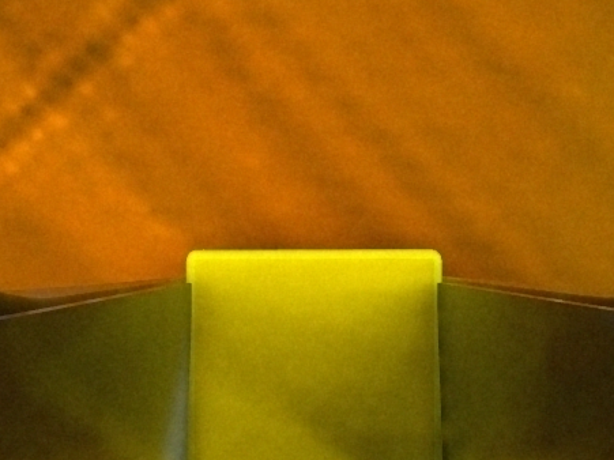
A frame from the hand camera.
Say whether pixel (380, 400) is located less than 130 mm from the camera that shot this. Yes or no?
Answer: Yes
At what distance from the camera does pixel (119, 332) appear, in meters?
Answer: 0.065 m
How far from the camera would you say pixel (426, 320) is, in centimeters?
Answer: 9.8 cm
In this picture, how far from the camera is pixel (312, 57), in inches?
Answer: 5.1 in
